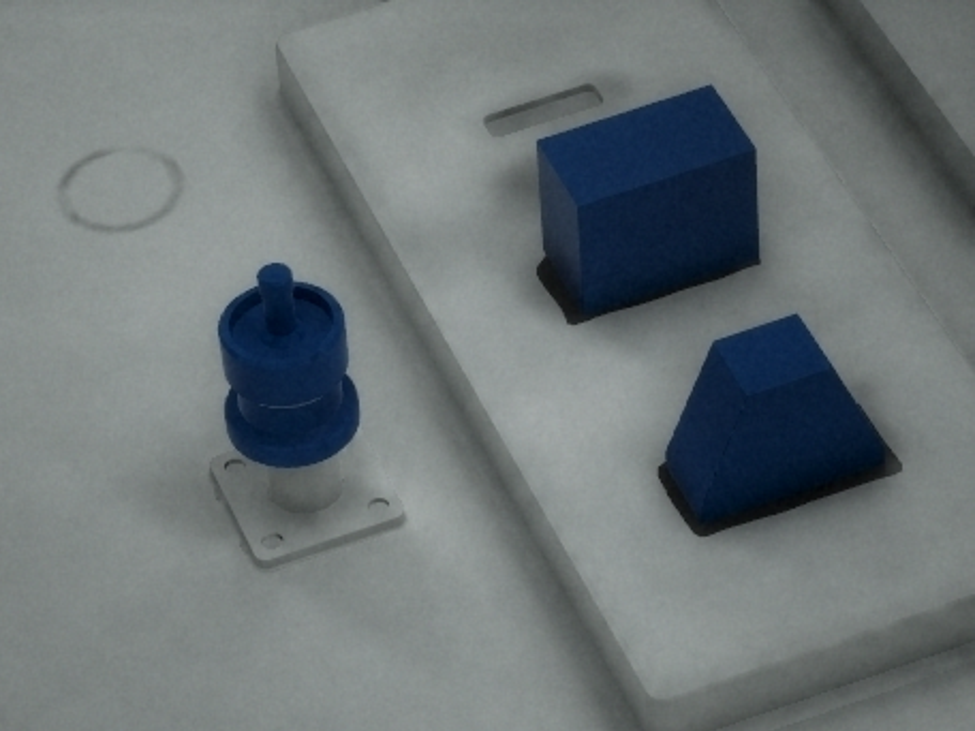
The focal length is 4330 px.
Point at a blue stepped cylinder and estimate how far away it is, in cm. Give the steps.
Location: (304, 340)
Edges: (224, 370), (348, 360)
Size in the image = √((348 − 224)² + (370 − 360)²) = 124 px
Real size ≈ 1.3 cm
Distance from the camera = focal length × real size / size in the image = 4330 × 1.3 / 124 = 45.4 cm
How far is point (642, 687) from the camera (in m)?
0.444
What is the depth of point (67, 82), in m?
0.530
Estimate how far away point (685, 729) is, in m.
0.446
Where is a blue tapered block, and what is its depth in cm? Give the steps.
Location: (762, 379)
Edges: (734, 333), (788, 495)
Size in the image = √((788 − 734)² + (495 − 333)²) = 171 px
Real size ≈ 1.9 cm
Distance from the camera = focal length × real size / size in the image = 4330 × 1.9 / 171 = 48.1 cm
